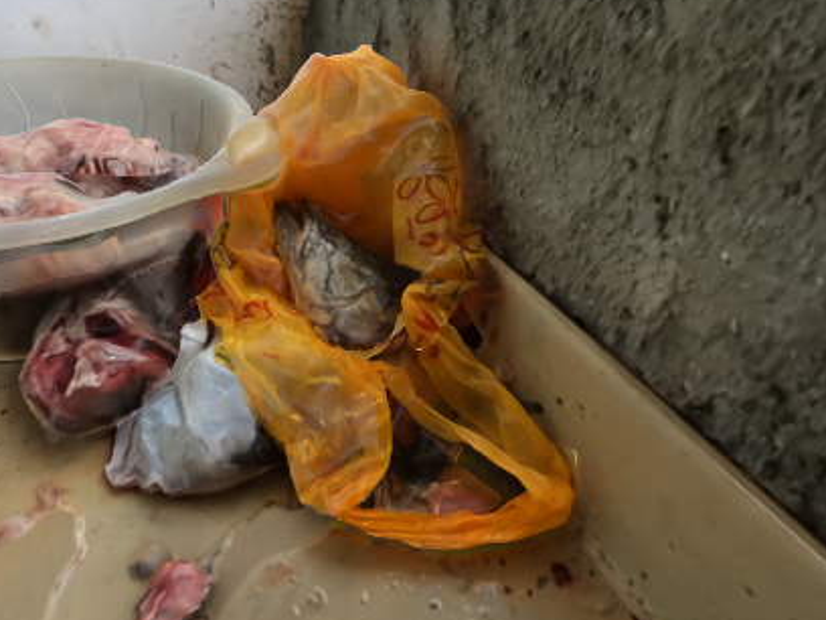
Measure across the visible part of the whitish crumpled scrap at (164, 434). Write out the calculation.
Real span ~ 7.7 cm
Opposite edges: (105, 469), (246, 387)
Span in pixels = sqrt((246 - 105)**2 + (469 - 387)**2) = 163 px
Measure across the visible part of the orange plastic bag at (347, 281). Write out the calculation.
Real span ~ 25.4 cm
Opposite edges: (279, 99), (448, 549)
Span in pixels = sqrt((448 - 279)**2 + (549 - 99)**2) = 481 px
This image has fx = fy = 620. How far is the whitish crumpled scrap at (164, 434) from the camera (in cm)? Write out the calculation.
Depth = focal length * real span / span in pixels = 620 * 7.7 / 163 = 29.3 cm
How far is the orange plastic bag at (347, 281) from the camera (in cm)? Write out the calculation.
Depth = focal length * real span / span in pixels = 620 * 25.4 / 481 = 32.7 cm
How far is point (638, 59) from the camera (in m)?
0.248
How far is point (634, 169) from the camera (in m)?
0.263
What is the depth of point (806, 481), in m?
0.214
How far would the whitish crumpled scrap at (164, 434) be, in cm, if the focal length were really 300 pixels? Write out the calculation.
Depth = focal length * real span / span in pixels = 300 * 7.7 / 163 = 14.2 cm
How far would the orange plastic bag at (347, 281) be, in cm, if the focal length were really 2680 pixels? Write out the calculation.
Depth = focal length * real span / span in pixels = 2680 * 25.4 / 481 = 141.5 cm
